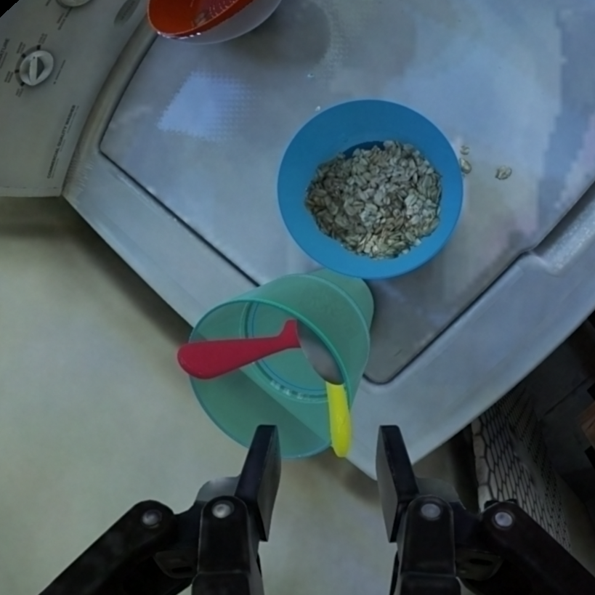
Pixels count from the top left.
Depth estimate for the spot at (567, 292), please. (Unit: cm) 20.0
Quick one: depth of the orange bowl at (198, 16)? (Unit: cm) 22.2
The spot at (21, 476) further away than the spot at (572, 412)? No
Which one is more distant from the lens: the spot at (447, 49) or the spot at (193, 156)? spot at (193, 156)
Can you tell how far the oats at (346, 235) is from the camera? (Unit: cm) 24.0
what depth is the spot at (407, 375) at
(Unit: cm) 26.6
Estimate the camera's range to the spot at (31, 470). (Unit: cm) 17.1
